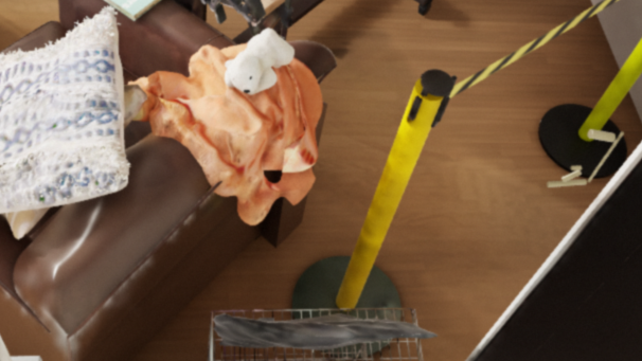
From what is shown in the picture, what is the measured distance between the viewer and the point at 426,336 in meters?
1.557

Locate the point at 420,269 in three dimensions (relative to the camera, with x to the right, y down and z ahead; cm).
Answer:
(32.0, 28.8, 251.1)

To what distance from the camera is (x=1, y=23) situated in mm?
2833

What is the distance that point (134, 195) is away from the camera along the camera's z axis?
4.982 ft

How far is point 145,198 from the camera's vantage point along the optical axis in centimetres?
152.0

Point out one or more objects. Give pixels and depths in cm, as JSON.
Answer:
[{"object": "dark cloth", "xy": [343, 332], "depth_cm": 150.6}, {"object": "barrier post", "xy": [330, 274], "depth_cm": 241.2}, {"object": "white stuffed toy", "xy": [252, 77], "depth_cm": 158.2}]

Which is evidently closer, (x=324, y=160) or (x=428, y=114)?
(x=428, y=114)

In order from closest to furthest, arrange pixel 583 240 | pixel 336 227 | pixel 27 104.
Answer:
pixel 583 240 → pixel 27 104 → pixel 336 227

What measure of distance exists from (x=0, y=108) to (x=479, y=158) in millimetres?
1726

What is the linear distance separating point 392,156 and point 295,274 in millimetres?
831

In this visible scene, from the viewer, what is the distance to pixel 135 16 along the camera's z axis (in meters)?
2.034

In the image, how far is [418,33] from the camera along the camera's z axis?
3123 mm

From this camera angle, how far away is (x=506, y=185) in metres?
2.754

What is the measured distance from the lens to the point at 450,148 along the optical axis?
9.225 feet

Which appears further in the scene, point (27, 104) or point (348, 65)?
point (348, 65)

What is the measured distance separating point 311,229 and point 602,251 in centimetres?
137.4

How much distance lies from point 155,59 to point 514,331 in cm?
119.5

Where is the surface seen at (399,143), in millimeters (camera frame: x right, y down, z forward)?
(170, -80, 1671)
